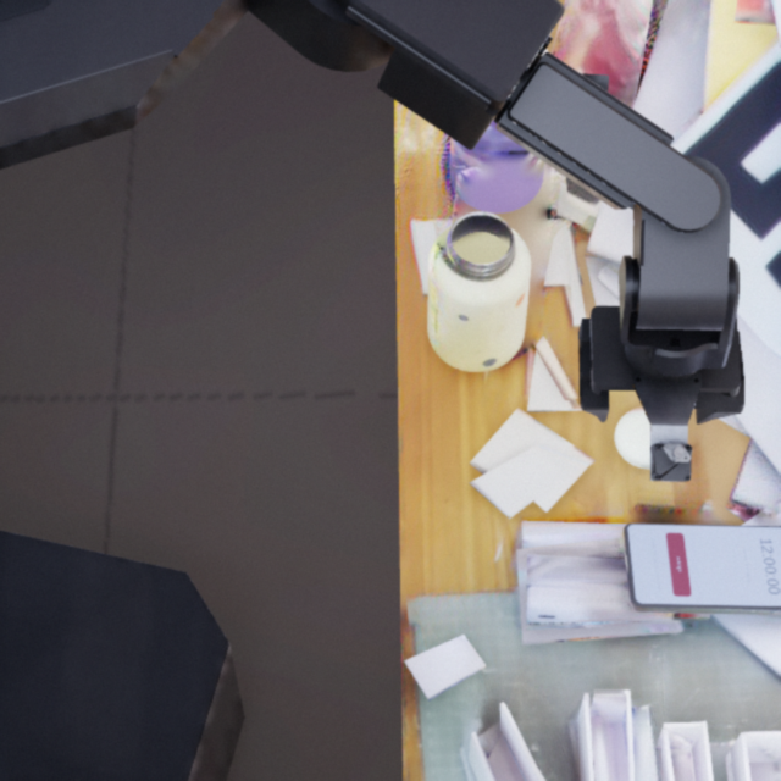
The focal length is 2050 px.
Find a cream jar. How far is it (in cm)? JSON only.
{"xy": [461, 273], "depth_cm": 148.2}
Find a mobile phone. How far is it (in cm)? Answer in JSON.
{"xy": [748, 570], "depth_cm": 146.9}
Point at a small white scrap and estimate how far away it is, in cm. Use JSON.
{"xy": [558, 267], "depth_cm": 162.1}
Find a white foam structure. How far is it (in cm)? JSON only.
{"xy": [604, 712], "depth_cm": 143.1}
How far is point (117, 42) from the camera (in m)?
1.27
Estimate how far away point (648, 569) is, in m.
1.47
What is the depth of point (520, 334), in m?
1.56
